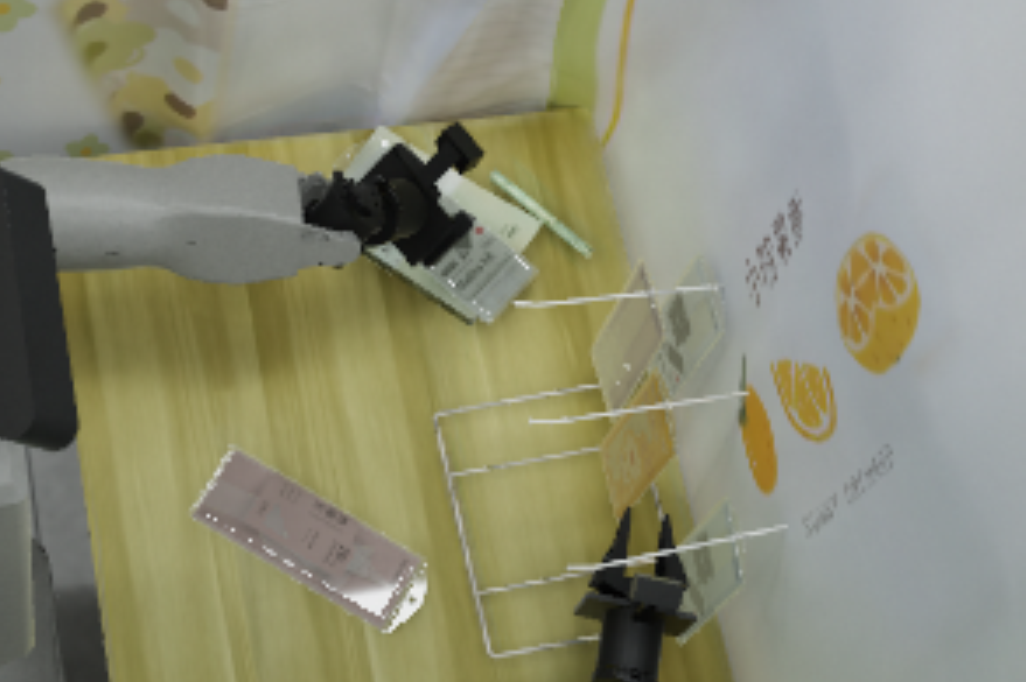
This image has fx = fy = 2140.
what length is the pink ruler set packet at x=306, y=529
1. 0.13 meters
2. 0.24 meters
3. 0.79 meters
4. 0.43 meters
2. 0.24 meters

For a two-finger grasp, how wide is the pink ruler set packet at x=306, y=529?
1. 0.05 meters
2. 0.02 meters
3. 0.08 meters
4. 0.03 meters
3. 0.08 meters

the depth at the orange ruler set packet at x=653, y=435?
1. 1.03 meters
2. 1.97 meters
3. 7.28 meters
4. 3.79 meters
2. 1.97 meters

